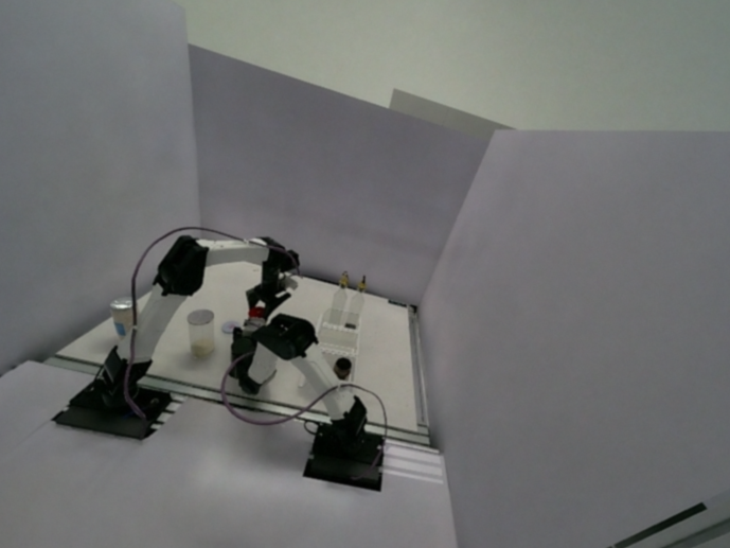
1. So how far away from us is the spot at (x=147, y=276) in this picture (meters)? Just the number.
1.119
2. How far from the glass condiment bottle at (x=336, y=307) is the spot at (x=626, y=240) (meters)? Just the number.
0.858
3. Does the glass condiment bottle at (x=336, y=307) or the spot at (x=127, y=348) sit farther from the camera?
glass condiment bottle at (x=336, y=307)
